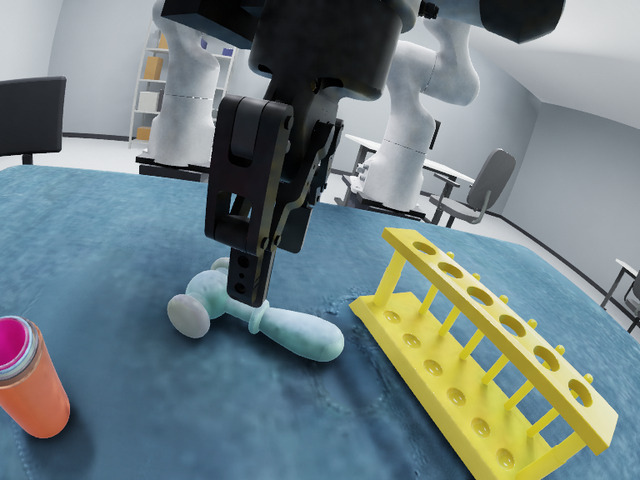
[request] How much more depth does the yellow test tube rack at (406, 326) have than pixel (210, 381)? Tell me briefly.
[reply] Roughly 82 mm.
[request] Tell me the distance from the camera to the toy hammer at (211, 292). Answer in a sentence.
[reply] Its depth is about 193 mm.
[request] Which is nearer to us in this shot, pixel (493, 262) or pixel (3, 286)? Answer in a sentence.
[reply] Pixel (3, 286) is in front.
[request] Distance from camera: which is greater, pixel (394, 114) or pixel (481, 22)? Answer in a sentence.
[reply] Pixel (394, 114) is further away.
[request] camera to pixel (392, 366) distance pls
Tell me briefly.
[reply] 213 mm, roughly.
